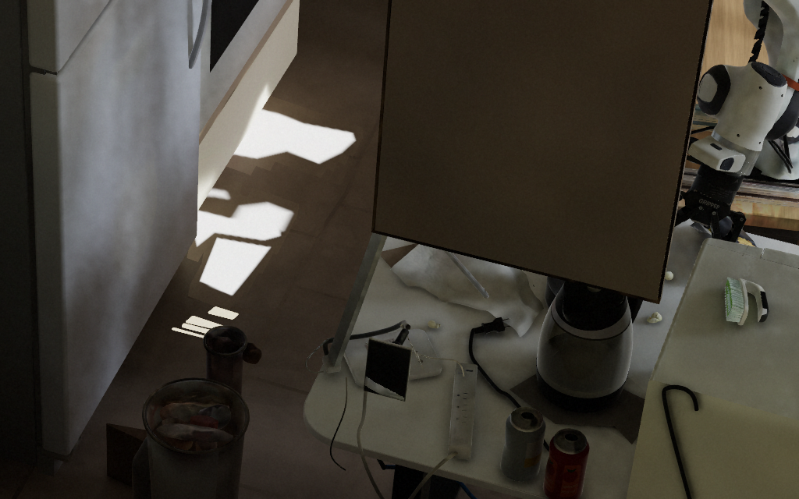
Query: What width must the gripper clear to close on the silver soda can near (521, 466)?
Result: Just about 0.06 metres.
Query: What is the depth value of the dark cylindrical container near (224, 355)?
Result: 4.72 metres.
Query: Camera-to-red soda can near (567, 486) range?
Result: Somewhere near 4.07 metres.
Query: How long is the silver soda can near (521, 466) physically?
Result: My estimate is 0.13 metres.
